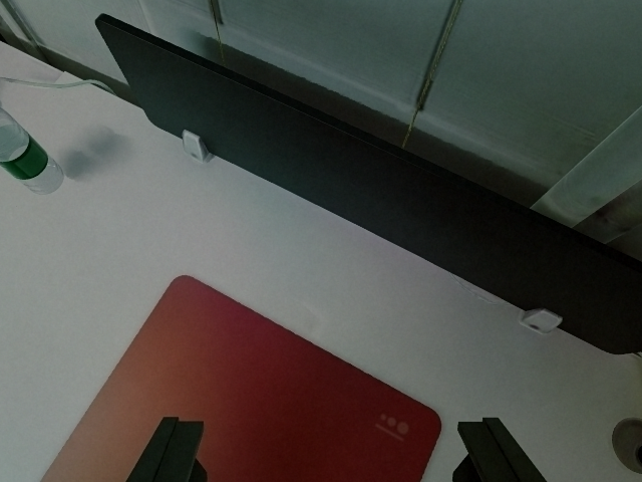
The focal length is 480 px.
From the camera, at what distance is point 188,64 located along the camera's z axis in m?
0.563

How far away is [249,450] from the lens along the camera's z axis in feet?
2.118

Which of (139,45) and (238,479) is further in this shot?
(238,479)

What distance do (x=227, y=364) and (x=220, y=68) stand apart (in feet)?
1.314

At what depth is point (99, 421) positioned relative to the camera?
0.649 meters

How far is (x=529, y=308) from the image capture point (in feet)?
2.308

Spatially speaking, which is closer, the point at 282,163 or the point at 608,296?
the point at 608,296

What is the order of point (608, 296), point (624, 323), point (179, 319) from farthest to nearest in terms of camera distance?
point (179, 319)
point (624, 323)
point (608, 296)

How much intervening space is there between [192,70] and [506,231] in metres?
0.415

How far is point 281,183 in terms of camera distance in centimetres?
75.3

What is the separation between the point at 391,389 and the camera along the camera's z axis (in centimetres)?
68.1

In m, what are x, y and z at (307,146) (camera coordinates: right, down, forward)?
(-0.017, -0.120, 0.601)

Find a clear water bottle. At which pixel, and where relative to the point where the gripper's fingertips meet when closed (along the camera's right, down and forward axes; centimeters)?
(8,141), offset (-42.5, -19.5, 47.3)

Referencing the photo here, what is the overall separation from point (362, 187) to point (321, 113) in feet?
0.423

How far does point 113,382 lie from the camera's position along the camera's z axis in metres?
0.667

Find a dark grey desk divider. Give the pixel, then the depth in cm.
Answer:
(591,293), 57.5 cm

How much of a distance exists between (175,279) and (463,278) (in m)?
0.439

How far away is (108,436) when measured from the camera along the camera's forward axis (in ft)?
2.109

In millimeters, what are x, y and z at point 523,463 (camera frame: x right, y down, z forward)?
(52, 57, 125)
